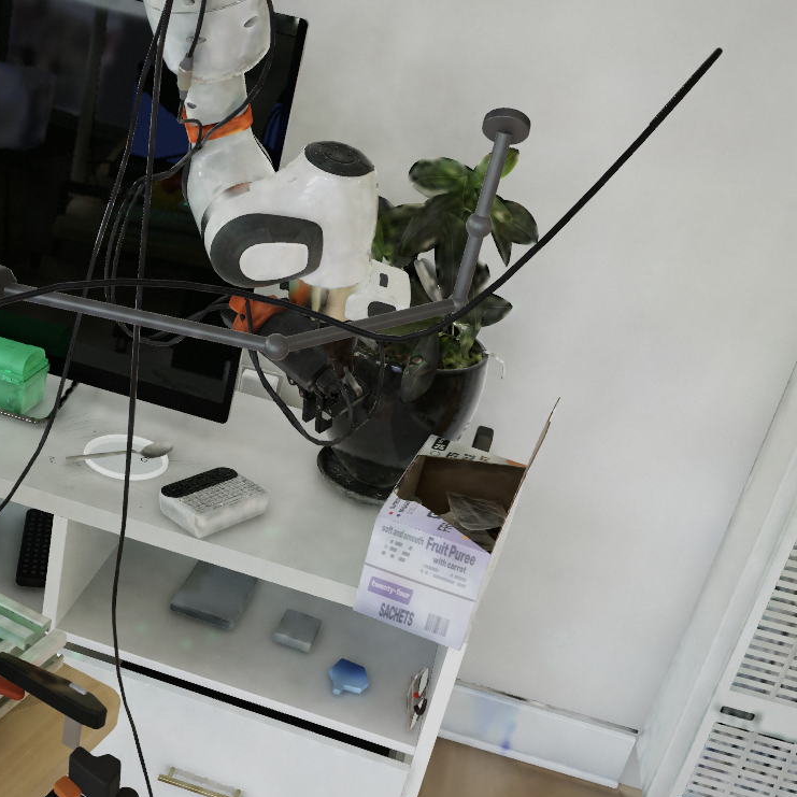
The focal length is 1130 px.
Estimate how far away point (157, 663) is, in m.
1.553
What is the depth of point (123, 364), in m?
1.682
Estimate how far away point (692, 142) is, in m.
1.617
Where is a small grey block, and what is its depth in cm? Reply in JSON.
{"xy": [286, 631], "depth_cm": 163.6}
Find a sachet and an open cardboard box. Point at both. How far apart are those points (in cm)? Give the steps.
Sachet: pixel (465, 515), depth ≈ 142.0 cm
Open cardboard box: pixel (433, 589), depth ≈ 131.6 cm
Difference across the image ≈ 9.5 cm
Depth difference = 142.0 − 131.6 = 10.4 cm
Total distance = √(difference across the image² + depth difference²) = √(9.5² + 10.4²) = 14.1 cm
